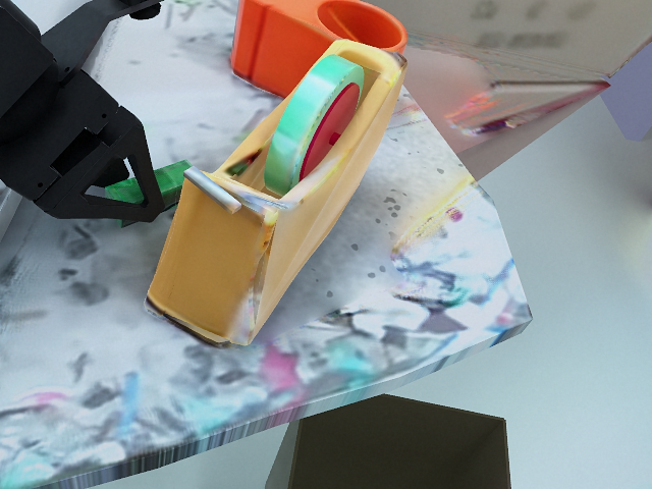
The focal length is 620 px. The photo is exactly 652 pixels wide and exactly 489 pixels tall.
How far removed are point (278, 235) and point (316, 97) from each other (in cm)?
7.9

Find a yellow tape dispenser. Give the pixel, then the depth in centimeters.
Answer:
(275, 176), 35.2 centimeters

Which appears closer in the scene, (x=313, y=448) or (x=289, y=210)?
(x=289, y=210)

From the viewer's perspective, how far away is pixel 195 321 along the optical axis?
352 mm

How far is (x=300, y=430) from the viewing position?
68.8 centimetres

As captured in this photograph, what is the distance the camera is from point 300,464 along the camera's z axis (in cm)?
90.0

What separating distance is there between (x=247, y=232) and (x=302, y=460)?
0.67 metres

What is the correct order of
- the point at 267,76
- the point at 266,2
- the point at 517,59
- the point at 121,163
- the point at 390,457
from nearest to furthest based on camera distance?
the point at 121,163, the point at 266,2, the point at 267,76, the point at 517,59, the point at 390,457

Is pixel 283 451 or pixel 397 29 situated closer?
pixel 397 29

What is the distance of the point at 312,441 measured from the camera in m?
0.84

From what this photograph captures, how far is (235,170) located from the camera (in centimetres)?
34.2

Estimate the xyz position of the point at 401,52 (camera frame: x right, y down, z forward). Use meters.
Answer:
(0.061, -0.154, 0.494)

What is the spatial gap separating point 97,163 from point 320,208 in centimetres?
12.4

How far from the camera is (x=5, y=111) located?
281mm

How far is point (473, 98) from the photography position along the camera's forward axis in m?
0.68

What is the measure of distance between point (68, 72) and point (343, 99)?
14.6 centimetres

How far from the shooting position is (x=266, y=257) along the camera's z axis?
318mm

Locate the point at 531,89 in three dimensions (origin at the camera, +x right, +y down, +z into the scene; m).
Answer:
(0.241, -0.182, 0.724)
